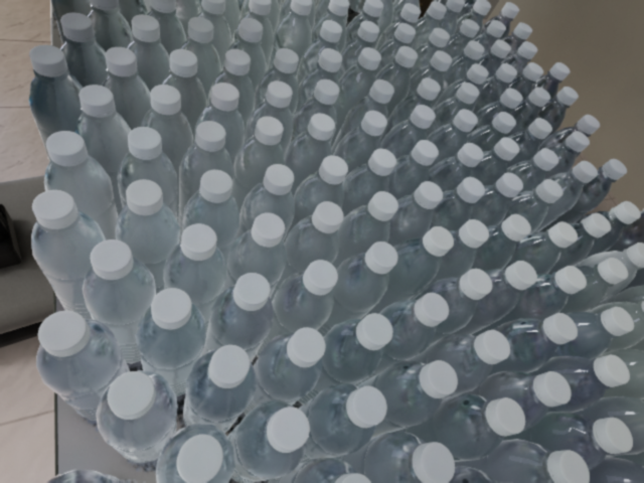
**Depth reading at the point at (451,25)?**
approximately 72.7 cm

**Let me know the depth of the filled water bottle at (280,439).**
approximately 28.0 cm

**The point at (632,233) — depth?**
approximately 58.8 cm

